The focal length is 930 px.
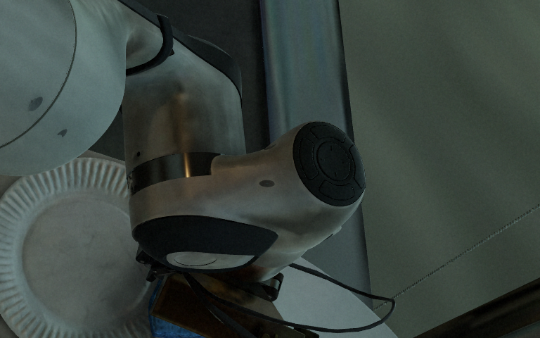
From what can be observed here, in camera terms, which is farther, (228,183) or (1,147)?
(228,183)

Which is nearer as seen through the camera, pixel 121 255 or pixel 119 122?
pixel 121 255

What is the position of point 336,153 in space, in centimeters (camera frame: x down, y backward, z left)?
(-1.2, -70.8, -5.0)

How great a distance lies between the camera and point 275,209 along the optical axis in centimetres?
69.4

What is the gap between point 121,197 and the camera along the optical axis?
3.370ft

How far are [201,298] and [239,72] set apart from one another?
18.6 cm

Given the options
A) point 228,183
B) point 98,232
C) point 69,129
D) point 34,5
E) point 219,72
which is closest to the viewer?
point 34,5

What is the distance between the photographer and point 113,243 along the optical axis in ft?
3.304

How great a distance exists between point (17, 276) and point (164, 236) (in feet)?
1.059

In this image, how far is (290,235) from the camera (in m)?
0.727

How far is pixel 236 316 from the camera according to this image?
81.1cm

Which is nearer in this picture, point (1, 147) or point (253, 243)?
point (1, 147)

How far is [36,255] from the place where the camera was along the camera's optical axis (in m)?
0.968

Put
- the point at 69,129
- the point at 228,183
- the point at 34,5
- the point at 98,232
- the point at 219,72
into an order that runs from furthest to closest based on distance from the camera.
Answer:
1. the point at 98,232
2. the point at 219,72
3. the point at 228,183
4. the point at 69,129
5. the point at 34,5

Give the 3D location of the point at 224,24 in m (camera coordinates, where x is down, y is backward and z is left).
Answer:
(-0.358, -2.326, 0.113)

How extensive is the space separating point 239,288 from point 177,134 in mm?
194

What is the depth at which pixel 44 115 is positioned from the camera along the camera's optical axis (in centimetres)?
47.6

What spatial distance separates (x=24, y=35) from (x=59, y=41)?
0.026m

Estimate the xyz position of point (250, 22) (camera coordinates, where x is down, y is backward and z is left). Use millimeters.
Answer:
(-369, -2361, 49)

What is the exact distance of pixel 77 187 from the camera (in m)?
1.013

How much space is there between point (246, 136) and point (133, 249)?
4.011ft

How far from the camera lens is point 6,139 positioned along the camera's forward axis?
0.474 m

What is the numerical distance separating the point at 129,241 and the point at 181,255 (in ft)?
1.048
